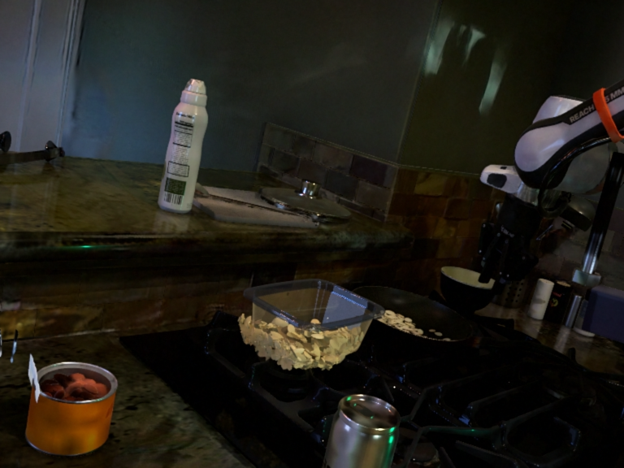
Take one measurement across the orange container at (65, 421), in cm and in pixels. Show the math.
Actual size ≈ 10.3 cm
Endpoints: (60, 457), (75, 362)
Size in the image = √((75 − 60)² + (457 − 362)²) = 96 px
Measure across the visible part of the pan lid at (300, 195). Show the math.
Actual size ≈ 15.7 cm
Endpoints: (273, 187), (350, 211)
Size in the image = √((350 − 273)² + (211 − 187)²) = 81 px
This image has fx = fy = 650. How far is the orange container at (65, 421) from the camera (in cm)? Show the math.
Depth = focal length × actual size ÷ size in the image = 650 × 10.3 ÷ 96 = 69.7 cm
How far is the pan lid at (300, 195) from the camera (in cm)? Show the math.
Depth = focal length × actual size ÷ size in the image = 650 × 15.7 ÷ 81 = 126.0 cm
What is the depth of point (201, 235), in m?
0.922
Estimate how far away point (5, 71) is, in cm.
224.3
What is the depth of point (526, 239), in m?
1.094
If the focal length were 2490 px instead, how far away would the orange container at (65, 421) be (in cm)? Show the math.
Depth = focal length × actual size ÷ size in the image = 2490 × 10.3 ÷ 96 = 267.2 cm
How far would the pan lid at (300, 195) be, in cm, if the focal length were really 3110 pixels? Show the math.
Depth = focal length × actual size ÷ size in the image = 3110 × 15.7 ÷ 81 = 602.8 cm
